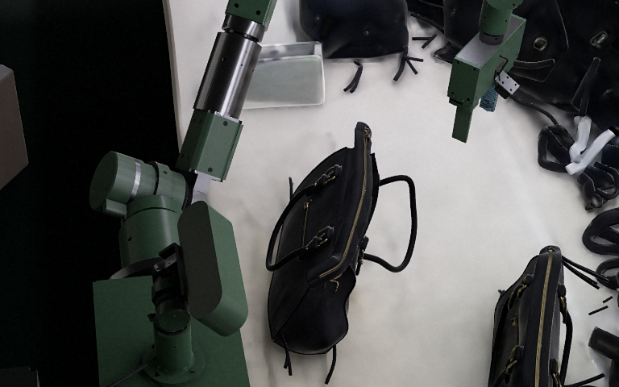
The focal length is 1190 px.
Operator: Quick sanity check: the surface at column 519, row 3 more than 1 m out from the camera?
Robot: Yep
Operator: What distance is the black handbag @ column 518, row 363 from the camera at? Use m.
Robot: Roughly 1.66 m
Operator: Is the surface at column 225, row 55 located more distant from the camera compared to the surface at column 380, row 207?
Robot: Nope
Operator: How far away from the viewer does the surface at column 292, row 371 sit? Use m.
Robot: Roughly 1.87 m
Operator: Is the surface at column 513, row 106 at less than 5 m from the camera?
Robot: Yep
